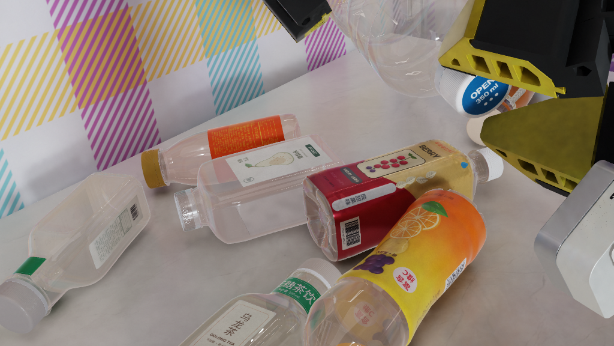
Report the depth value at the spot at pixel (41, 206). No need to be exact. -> approx. 66 centimetres
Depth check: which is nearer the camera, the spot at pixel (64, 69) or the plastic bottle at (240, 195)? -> the plastic bottle at (240, 195)
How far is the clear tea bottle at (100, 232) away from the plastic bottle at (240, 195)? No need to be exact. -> approx. 12 centimetres
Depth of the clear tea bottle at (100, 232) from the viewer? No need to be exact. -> approx. 53 centimetres
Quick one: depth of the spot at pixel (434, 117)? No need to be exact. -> approx. 75 centimetres
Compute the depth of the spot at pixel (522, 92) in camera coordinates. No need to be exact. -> approx. 70 centimetres
